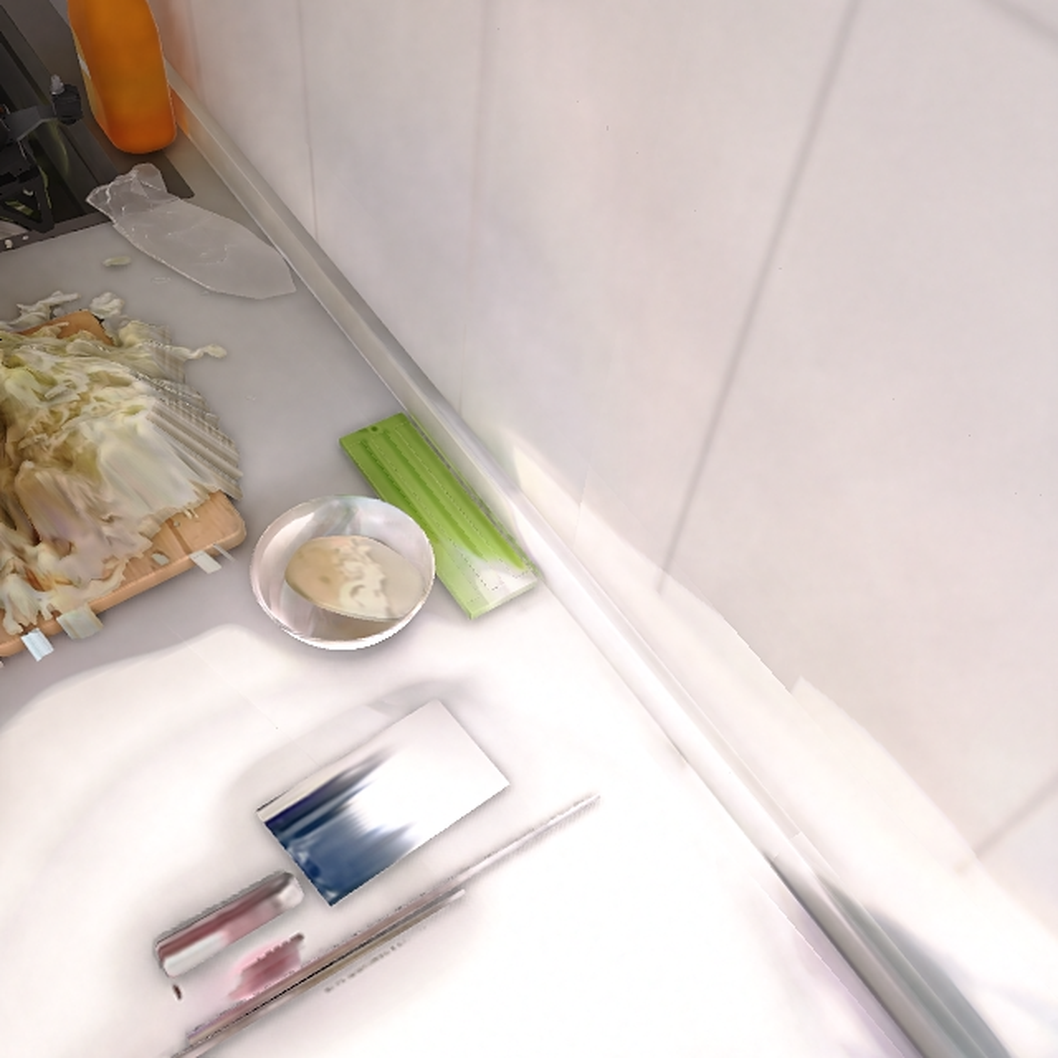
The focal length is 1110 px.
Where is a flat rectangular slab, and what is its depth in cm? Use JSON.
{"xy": [384, 822], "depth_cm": 88.9}
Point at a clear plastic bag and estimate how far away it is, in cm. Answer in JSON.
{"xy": [215, 266], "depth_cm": 126.2}
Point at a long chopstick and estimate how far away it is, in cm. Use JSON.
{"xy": [356, 954], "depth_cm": 82.4}
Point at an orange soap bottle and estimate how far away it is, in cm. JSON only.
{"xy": [136, 123], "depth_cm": 134.5}
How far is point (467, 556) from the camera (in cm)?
104.5
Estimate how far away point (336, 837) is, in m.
0.878
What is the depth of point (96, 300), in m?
1.216
